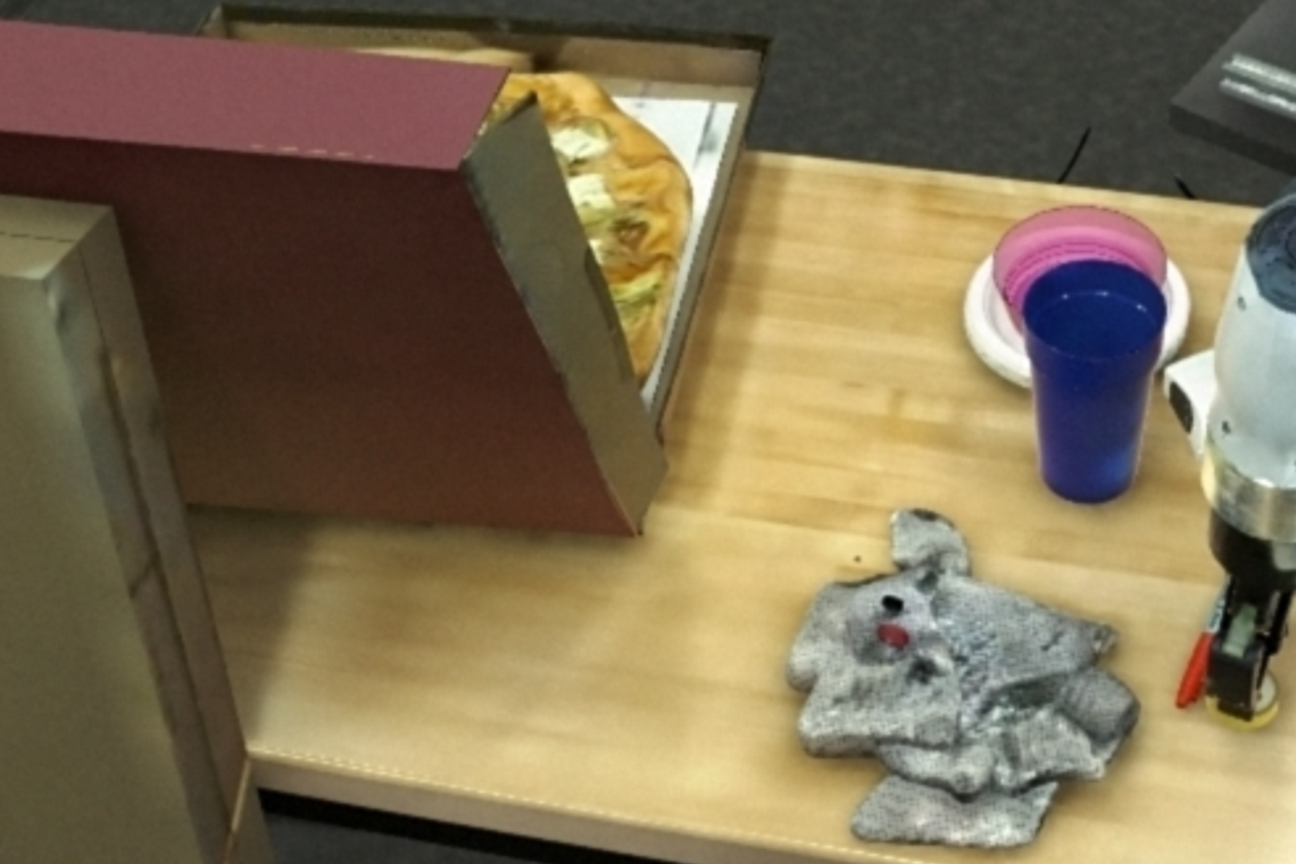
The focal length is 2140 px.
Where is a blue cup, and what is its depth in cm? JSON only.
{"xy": [1099, 388], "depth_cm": 129.9}
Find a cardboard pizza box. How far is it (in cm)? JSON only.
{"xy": [362, 222], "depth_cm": 105.7}
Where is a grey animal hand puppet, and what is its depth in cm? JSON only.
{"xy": [923, 657], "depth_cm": 126.7}
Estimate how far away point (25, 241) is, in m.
1.050
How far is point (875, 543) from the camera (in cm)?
138.6
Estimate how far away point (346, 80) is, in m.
1.009
